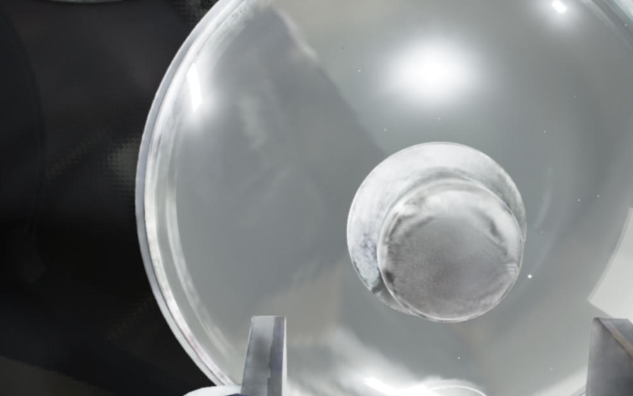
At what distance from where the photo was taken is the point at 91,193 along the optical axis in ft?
1.101

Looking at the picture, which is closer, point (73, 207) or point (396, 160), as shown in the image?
point (396, 160)

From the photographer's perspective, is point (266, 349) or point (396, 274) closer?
point (266, 349)

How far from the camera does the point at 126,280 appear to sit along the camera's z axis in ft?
1.136

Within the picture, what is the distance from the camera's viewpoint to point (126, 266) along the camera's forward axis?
0.344 metres

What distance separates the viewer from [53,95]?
0.324 meters

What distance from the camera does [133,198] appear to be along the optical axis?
337 millimetres

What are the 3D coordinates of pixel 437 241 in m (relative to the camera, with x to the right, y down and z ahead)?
(0.034, 0.012, 0.206)

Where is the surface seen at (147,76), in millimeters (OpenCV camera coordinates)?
(-74, -54, 323)

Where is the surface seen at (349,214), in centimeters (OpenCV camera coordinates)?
(1.0, 0.5, 23.1)

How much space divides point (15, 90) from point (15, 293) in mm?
95

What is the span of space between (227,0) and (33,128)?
0.453 ft

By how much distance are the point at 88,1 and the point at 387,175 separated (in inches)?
6.46

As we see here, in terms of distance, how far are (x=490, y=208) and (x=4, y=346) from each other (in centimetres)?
25.5

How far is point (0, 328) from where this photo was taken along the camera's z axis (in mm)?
349

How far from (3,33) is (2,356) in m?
0.152

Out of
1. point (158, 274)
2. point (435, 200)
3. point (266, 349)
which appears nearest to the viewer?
point (266, 349)

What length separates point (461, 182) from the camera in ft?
0.681

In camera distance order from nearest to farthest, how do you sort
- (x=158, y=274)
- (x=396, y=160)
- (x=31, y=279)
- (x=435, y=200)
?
(x=435, y=200) < (x=396, y=160) < (x=158, y=274) < (x=31, y=279)

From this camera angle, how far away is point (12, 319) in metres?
0.348

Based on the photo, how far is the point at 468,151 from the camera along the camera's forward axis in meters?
0.226

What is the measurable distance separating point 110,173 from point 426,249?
7.08 inches

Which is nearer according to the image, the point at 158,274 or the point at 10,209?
the point at 158,274
